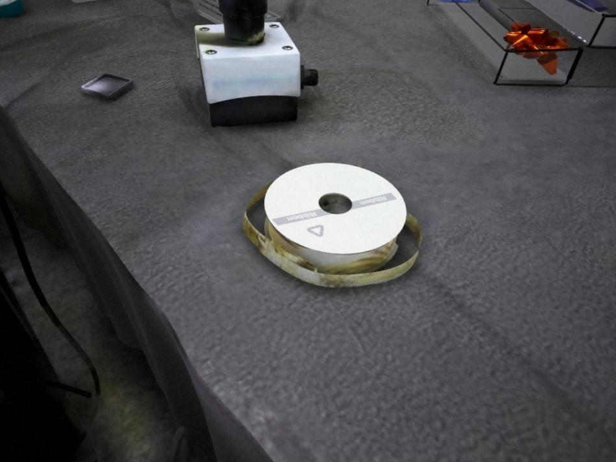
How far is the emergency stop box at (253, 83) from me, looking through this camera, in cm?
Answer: 33.6
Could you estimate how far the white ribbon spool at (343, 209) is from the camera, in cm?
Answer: 28.0
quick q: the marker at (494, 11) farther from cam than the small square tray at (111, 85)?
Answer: yes
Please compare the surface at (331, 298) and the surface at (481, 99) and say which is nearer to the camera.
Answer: surface at (331, 298)
